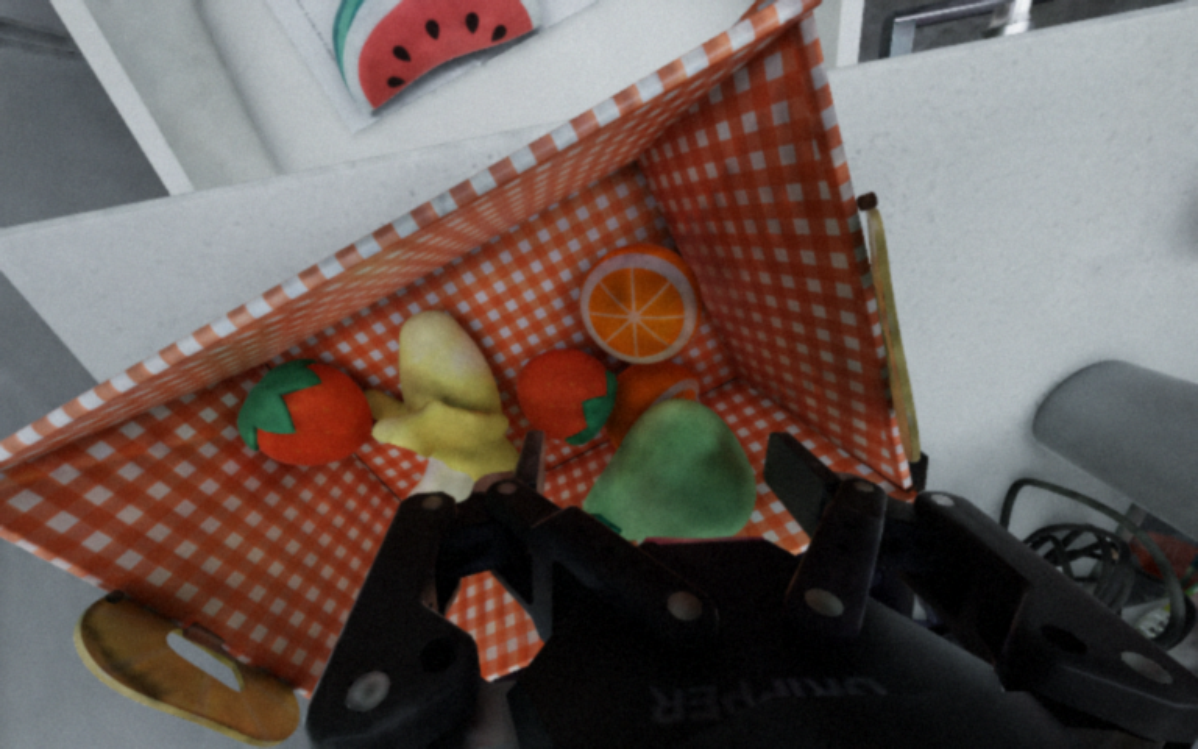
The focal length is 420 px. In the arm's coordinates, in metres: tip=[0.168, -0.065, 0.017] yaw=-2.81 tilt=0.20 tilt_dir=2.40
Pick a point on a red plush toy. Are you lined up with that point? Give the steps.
Red plush toy: at (577, 386)
Going straight down, the gripper lands at: (641, 415)
Gap right in the image ≈ -0.029 m
Gap up in the image ≈ 0.012 m
Image right, in the arm's axes = (cos(yaw), sin(yaw)) = (cos(-2.81), sin(-2.81)) = (-0.946, -0.326)
Image up, in the arm's axes = (-sin(yaw), cos(yaw)) = (0.326, -0.946)
Move = gap right × image right + gap up × image up = -0.029 × (-0.946, -0.326) + 0.012 × (0.326, -0.946) = (0.031, -0.002) m
Target = tip + move = (0.168, -0.065) + (0.031, -0.002) = (0.199, -0.067) m
Distance to move = √(0.031² + (-0.002)²) = 0.031 m
Lined up (within 0.02 m)? 0.031 ≥ 0.02, so no
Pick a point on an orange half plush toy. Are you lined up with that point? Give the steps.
Orange half plush toy: at (624, 294)
Going straight down, the gripper lands at: (641, 415)
Gap right in the image ≈ -0.009 m
Gap up in the image ≈ 0.053 m
Image right, in the arm's axes = (cos(yaw), sin(yaw)) = (cos(-2.81), sin(-2.81)) = (-0.946, -0.326)
Image up, in the arm's axes = (-sin(yaw), cos(yaw)) = (0.326, -0.946)
Move = gap right × image right + gap up × image up = -0.009 × (-0.946, -0.326) + 0.053 × (0.326, -0.946) = (0.026, -0.047) m
Target = tip + move = (0.168, -0.065) + (0.026, -0.047) = (0.194, -0.112) m
Distance to move = √(0.026² + (-0.047)²) = 0.054 m
Lined up (within 0.02 m)? 0.054 ≥ 0.02, so no
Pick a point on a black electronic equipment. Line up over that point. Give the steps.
Black electronic equipment: at (1109, 584)
Going straight down, the gripper lands at: (641, 415)
Gap right in the image ≈ 0.359 m
Gap up in the image ≈ -0.158 m
Image right, in the arm's axes = (cos(yaw), sin(yaw)) = (cos(-2.81), sin(-2.81)) = (-0.946, -0.326)
Image up, in the arm's axes = (-sin(yaw), cos(yaw)) = (0.326, -0.946)
Move = gap right × image right + gap up × image up = 0.359 × (-0.946, -0.326) + (-0.158) × (0.326, -0.946) = (-0.391, 0.032) m
Target = tip + move = (0.168, -0.065) + (-0.391, 0.032) = (-0.223, -0.033) m
Distance to move = √((-0.391)² + 0.032²) = 0.392 m
Already lined up (within 0.02 m)? 0.392 ≥ 0.02, so no
